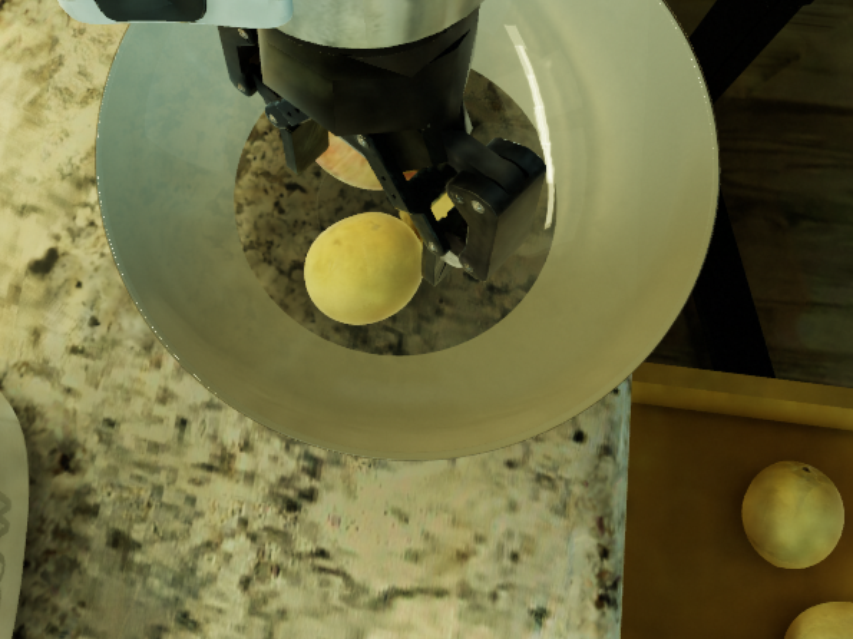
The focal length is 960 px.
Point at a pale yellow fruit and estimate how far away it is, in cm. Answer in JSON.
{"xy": [789, 523], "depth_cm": 60.9}
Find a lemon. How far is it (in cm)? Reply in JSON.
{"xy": [376, 245], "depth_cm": 47.5}
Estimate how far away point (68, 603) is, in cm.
49.7
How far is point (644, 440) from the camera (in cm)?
68.0
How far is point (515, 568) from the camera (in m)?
0.500
